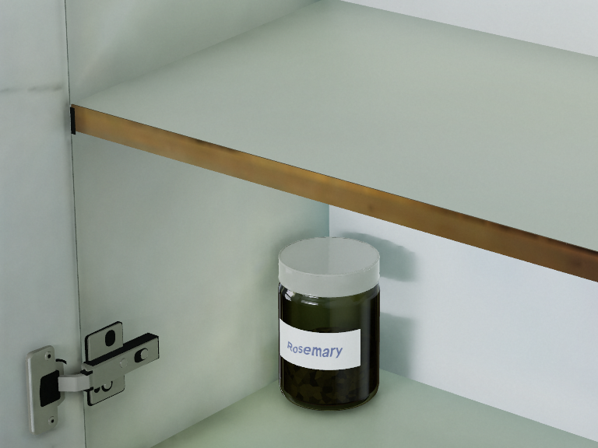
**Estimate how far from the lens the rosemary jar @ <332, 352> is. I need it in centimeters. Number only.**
181

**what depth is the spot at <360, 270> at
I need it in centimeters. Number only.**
180

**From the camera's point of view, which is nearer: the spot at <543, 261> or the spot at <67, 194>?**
spot at <543, 261>

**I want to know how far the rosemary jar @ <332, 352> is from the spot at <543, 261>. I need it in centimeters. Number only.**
43

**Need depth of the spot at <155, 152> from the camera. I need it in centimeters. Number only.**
159

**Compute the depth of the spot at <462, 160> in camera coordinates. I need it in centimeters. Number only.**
151

